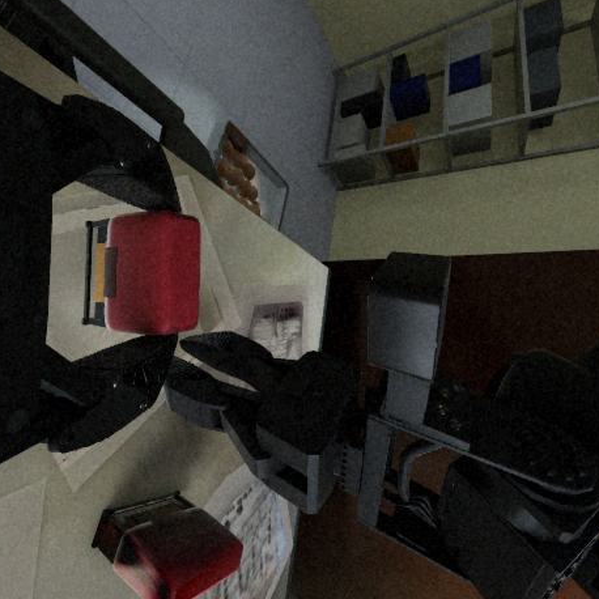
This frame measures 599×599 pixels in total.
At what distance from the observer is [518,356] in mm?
232

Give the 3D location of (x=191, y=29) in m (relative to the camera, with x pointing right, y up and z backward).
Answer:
(-0.526, 1.318, -1.169)

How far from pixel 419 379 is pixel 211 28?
1.91m

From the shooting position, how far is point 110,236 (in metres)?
0.16

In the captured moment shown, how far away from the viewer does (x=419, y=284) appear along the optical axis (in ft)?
0.39

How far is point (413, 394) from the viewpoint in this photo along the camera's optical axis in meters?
0.14

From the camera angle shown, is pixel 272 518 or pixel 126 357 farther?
pixel 272 518

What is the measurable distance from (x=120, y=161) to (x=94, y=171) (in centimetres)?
1.3

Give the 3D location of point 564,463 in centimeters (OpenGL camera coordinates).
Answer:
(11.0, -6.4, -14.3)

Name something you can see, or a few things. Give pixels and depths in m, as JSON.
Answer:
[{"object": "red self-inking stamp", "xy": [154, 262], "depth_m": 0.145}]

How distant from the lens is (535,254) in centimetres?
48.7

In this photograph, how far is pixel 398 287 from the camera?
0.396 feet

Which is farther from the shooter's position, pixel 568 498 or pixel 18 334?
pixel 568 498

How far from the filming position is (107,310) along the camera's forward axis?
0.17 m

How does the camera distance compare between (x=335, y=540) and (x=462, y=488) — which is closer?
(x=462, y=488)

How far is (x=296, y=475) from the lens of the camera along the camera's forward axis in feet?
0.65

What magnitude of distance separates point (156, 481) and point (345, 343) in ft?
1.32

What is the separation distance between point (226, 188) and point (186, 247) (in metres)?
1.39
